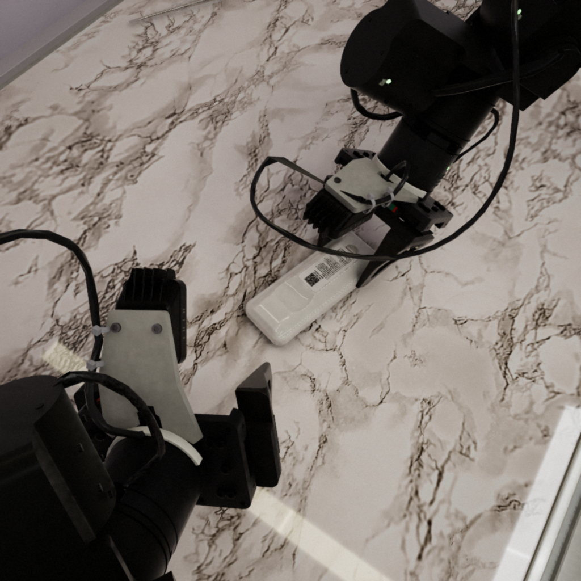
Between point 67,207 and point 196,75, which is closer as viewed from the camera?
point 67,207

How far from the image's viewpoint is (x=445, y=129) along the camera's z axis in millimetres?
439

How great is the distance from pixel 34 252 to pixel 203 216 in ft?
0.543

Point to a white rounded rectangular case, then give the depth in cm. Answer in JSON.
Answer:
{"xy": [277, 305], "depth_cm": 49.5}

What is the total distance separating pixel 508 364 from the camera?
501 mm

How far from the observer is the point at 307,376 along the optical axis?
1.603 feet

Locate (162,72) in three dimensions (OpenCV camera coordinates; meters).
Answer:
(-0.154, -0.262, 0.677)

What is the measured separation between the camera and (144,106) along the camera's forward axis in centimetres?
64.8

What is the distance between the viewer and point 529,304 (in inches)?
20.97

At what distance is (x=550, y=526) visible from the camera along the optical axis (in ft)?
1.435

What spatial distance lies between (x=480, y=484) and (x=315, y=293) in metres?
0.207

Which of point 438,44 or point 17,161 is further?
point 17,161

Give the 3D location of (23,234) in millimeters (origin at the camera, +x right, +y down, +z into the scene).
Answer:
(-121, -25, 254)

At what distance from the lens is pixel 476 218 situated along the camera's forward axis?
39.7 centimetres

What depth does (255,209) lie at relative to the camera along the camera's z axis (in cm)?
45.1

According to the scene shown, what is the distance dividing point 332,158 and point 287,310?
0.692 ft

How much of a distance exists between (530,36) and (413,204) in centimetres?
14.4

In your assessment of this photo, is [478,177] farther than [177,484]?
Yes
